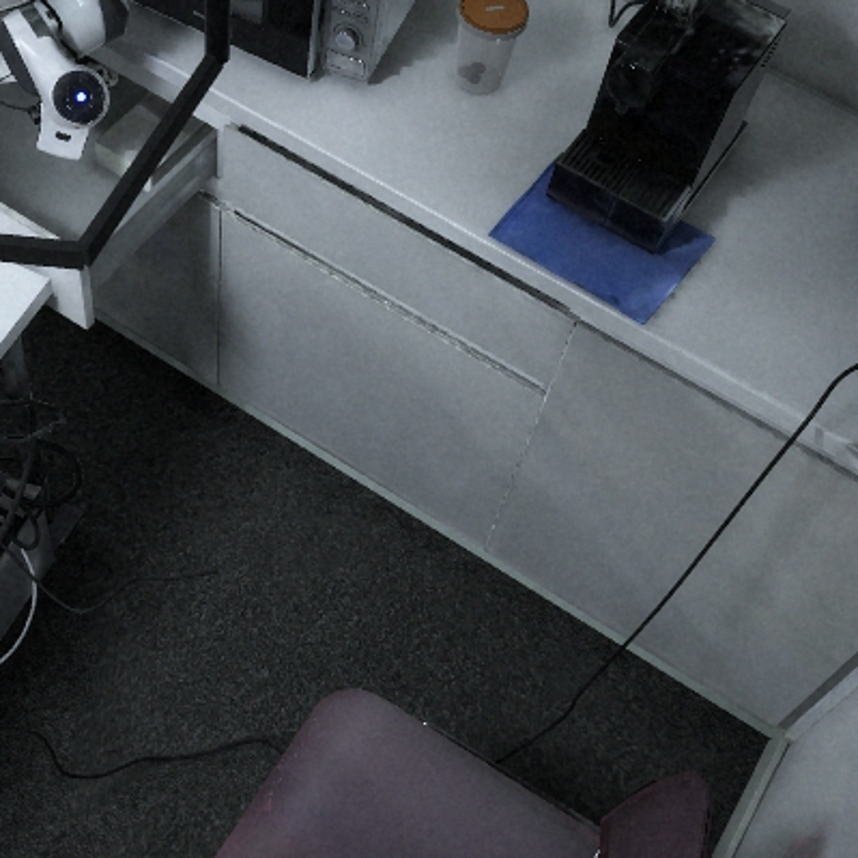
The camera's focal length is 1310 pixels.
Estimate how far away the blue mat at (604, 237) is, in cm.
182.2
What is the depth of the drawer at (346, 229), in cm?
200.2
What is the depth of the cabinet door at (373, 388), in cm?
228.7
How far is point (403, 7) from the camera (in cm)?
193.9
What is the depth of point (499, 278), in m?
1.845
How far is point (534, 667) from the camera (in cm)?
243.9
